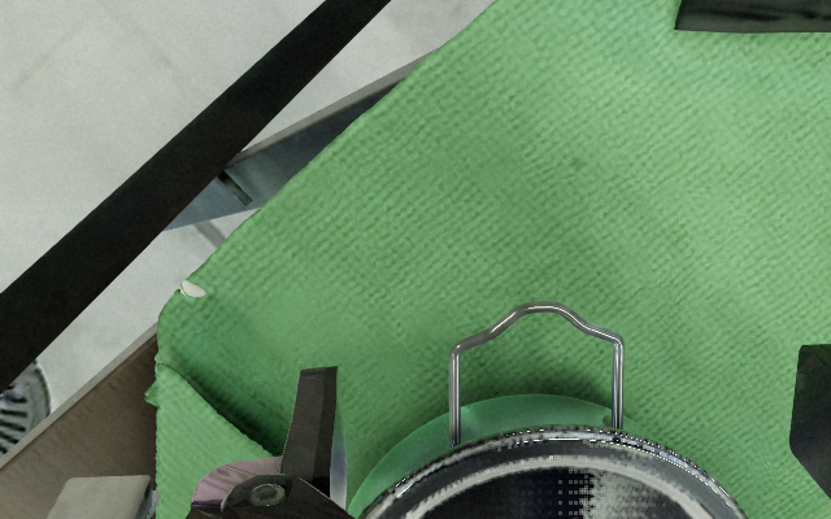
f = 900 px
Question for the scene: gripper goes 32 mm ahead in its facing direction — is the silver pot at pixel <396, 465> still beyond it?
no

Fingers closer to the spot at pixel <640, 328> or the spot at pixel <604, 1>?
spot at pixel <640, 328>

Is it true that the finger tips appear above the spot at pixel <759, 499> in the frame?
yes

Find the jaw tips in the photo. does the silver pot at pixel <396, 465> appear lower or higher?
lower

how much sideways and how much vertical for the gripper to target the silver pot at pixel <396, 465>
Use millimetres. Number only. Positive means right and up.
(-30, -29)

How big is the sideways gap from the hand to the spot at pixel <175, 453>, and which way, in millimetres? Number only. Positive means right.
-79

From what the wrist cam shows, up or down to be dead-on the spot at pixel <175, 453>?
down

